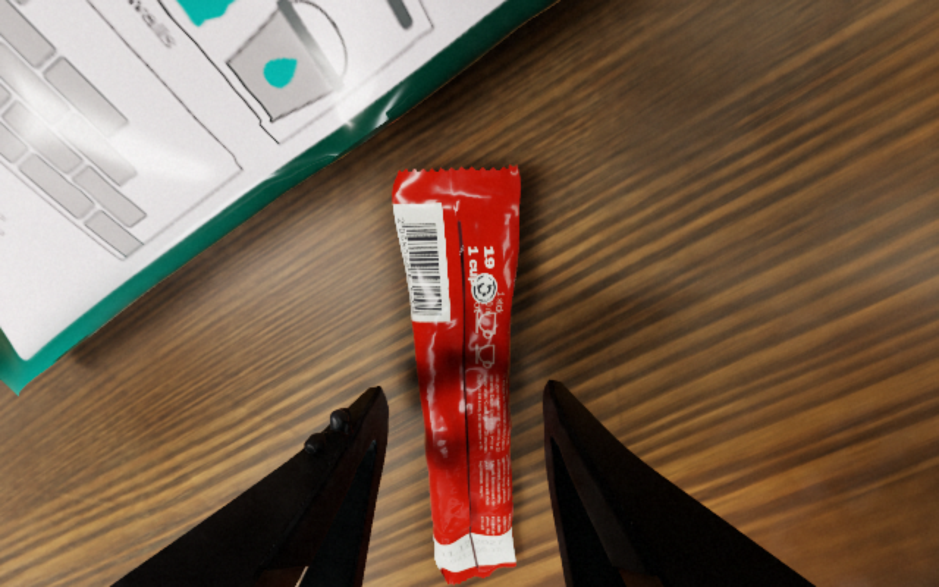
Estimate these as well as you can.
fingertips to the red packet at pixel (x=473, y=210) along approach axis (mm) = 8
the red packet at pixel (x=473, y=210) L-R distance from jaws (mm) = right: 3
TCP centering move for the point at (x=596, y=33) (mm) = right: 33, up: 94
the point at (x=807, y=341) sideways correction (mm) = right: 109
